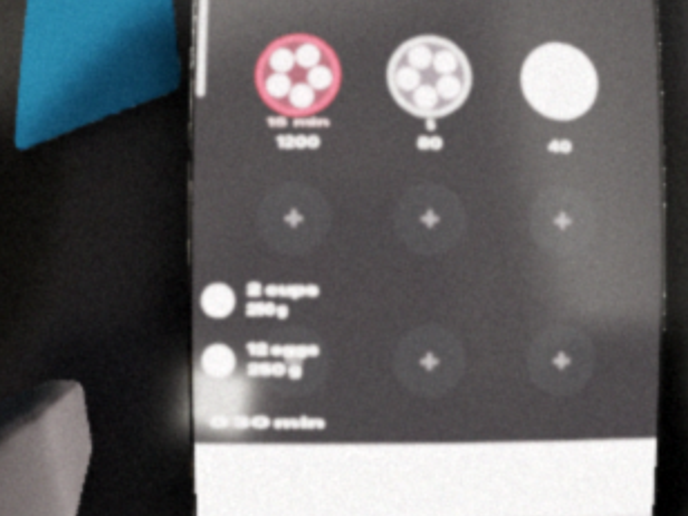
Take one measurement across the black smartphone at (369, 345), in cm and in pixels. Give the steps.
Actual size ≈ 7.1 cm
Opposite edges: (188, 345), (663, 345)
Size in the image = 663 - 188 = 475 px
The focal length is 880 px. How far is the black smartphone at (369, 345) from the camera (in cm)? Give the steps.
Distance from the camera = focal length × actual size / size in the image = 880 × 7.1 / 475 = 13.2 cm
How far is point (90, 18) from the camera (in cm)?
13.0
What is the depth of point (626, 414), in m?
0.130
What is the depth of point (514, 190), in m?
0.127
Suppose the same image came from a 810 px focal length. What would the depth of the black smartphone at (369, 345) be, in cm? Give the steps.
Distance from the camera = focal length × actual size / size in the image = 810 × 7.1 / 475 = 12.1 cm
